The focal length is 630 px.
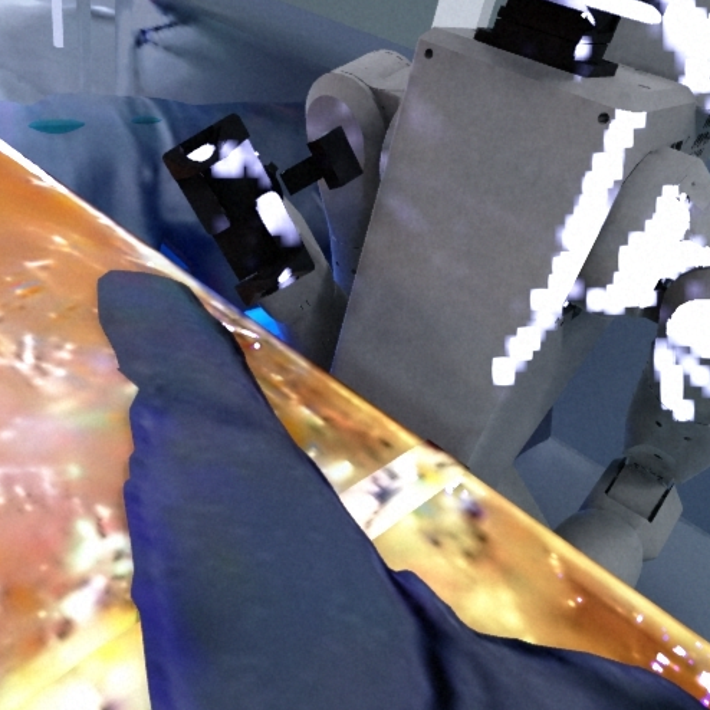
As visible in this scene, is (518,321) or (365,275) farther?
(365,275)

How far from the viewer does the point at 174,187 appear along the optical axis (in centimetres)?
148.6

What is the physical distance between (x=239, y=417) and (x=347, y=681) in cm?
20.4

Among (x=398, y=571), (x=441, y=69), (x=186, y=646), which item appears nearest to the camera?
(x=186, y=646)

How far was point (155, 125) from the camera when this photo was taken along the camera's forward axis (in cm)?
149.3

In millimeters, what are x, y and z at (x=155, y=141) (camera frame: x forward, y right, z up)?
(1473, -469, 501)

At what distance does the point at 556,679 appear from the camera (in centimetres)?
35.2

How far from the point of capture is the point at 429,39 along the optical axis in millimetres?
513

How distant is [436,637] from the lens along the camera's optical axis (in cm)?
35.8

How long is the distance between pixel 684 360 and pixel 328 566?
1.304ft

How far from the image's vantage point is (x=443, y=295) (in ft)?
1.90

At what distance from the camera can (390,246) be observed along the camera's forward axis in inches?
23.59

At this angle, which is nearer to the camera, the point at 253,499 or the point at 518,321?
the point at 253,499

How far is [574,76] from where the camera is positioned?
1.522 feet

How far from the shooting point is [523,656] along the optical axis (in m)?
0.37

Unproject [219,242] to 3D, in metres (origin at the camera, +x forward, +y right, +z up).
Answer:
(0.535, -0.116, 0.096)

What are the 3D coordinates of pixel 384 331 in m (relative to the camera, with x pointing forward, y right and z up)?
(0.637, 0.029, 0.023)

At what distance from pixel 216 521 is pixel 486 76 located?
1.248 ft

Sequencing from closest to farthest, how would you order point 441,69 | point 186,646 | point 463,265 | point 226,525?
point 186,646 → point 226,525 → point 441,69 → point 463,265

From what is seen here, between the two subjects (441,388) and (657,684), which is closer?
(657,684)

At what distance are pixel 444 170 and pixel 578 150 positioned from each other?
0.363 ft

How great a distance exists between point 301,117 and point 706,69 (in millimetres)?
1276

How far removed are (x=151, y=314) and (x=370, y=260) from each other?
0.702 feet
